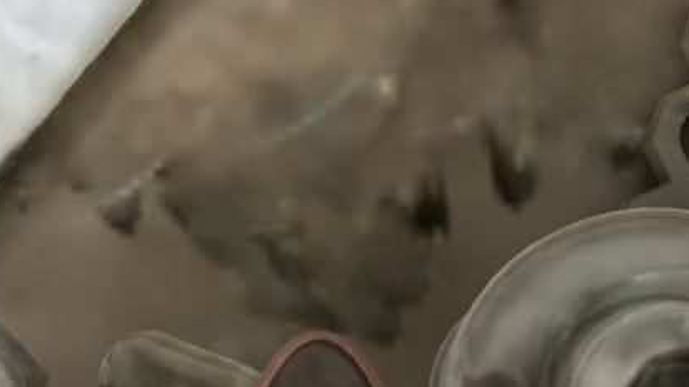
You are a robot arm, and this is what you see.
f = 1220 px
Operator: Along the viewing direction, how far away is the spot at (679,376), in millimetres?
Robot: 171 millimetres.
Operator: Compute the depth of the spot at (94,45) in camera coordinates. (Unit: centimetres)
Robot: 42.5 centimetres.
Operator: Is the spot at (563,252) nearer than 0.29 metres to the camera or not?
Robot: Yes.
